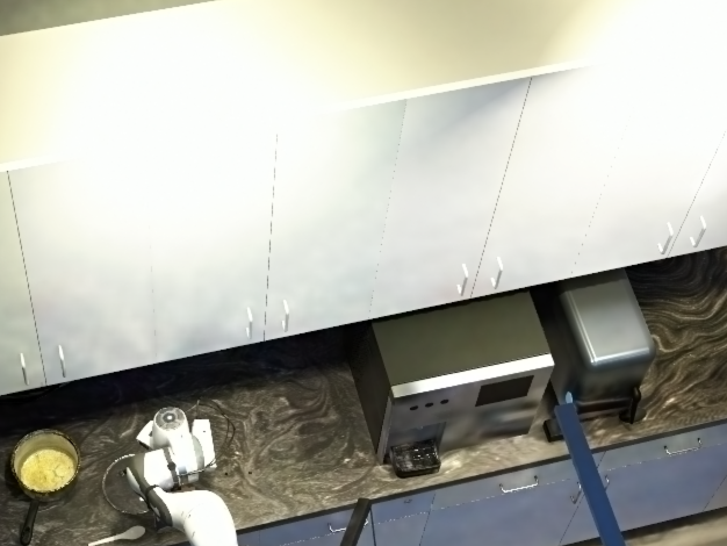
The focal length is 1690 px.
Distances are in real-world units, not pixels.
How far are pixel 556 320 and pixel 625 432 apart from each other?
0.387m

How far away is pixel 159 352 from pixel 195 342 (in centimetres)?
8.9

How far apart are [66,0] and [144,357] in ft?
3.271

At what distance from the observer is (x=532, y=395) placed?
4.333m

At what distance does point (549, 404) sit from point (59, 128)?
1833 mm

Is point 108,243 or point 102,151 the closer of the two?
point 102,151

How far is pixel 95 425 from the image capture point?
14.652 ft

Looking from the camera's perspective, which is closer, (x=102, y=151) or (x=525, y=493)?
(x=102, y=151)

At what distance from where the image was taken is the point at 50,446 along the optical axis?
4407 millimetres

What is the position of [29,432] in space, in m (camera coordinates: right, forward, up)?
(-0.880, 4.440, -0.421)

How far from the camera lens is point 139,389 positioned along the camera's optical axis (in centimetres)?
453.0

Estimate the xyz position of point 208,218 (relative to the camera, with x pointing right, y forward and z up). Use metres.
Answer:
(-0.327, 3.571, 0.114)

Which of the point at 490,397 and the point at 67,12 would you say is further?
the point at 490,397

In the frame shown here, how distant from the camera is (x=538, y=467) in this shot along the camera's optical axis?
458.6 centimetres

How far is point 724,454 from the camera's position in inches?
193.52

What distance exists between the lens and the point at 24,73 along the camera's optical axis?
3347 millimetres

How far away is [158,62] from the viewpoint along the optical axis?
3388 millimetres

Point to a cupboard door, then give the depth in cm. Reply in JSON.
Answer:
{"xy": [343, 257], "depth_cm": 387.1}
